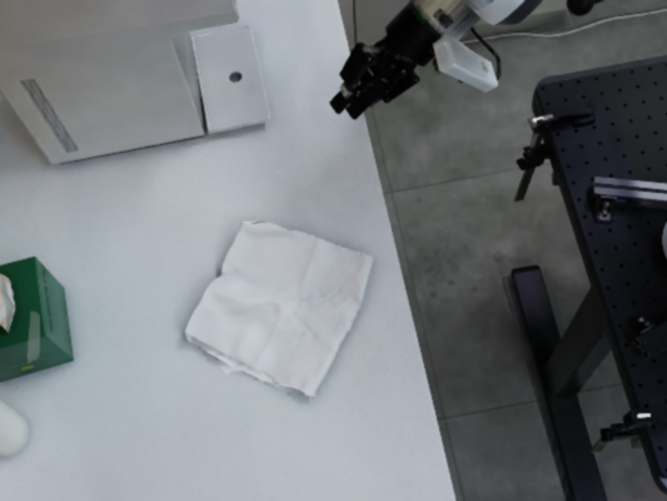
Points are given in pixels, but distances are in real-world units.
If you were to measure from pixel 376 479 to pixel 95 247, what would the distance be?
0.522 meters

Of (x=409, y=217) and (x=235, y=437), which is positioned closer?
(x=235, y=437)

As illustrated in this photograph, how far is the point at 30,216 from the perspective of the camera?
51.18 inches

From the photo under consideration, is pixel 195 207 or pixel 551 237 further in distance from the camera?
pixel 551 237

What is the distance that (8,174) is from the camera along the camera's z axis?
1.331 m

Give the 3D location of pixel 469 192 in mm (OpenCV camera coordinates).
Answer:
(347, -148, 2235)

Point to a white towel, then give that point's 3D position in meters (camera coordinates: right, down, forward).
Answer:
(254, 304), at (-0.108, 0.075, 1.199)

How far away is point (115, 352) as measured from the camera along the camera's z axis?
1205mm

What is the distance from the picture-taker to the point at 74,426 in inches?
45.90

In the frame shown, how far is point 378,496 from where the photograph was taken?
110.9cm

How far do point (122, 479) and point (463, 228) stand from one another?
4.160ft

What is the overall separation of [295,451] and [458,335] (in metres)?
1.008

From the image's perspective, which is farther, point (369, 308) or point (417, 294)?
point (417, 294)

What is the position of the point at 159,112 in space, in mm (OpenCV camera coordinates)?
(-249, -198, 1248)

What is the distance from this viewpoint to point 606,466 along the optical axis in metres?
1.942

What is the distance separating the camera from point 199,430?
1.155 meters

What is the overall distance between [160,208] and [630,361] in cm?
71.1

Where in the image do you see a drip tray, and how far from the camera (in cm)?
(239, 107), 133.1 cm

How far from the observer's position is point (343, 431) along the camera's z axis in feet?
3.756
